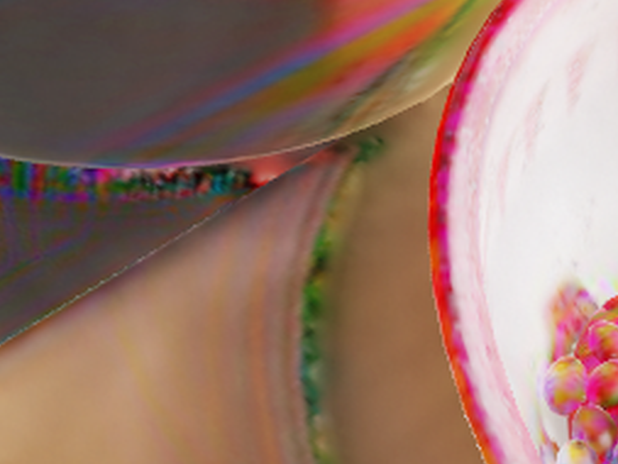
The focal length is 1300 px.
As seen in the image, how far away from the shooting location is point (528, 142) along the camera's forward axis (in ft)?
0.73

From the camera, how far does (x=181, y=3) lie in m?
0.19

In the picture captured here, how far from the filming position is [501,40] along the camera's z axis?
0.20 metres

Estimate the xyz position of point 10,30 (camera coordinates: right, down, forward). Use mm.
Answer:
(-46, -31, 197)

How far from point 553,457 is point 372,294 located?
48 mm

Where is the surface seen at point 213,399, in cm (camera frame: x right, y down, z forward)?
(-1.6, 2.9, 22.3)

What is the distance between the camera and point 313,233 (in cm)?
24.8

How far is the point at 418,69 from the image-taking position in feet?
0.79

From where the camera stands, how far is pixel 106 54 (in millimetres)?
202

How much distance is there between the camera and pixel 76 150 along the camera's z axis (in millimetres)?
230

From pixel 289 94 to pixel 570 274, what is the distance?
5.8 cm

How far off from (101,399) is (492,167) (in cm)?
7.5

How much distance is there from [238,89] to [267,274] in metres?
0.04

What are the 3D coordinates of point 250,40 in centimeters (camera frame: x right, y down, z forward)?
(-0.9, -3.0, 20.5)

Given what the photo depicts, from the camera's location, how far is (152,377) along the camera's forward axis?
22.3cm

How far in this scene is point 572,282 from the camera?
9.21 inches
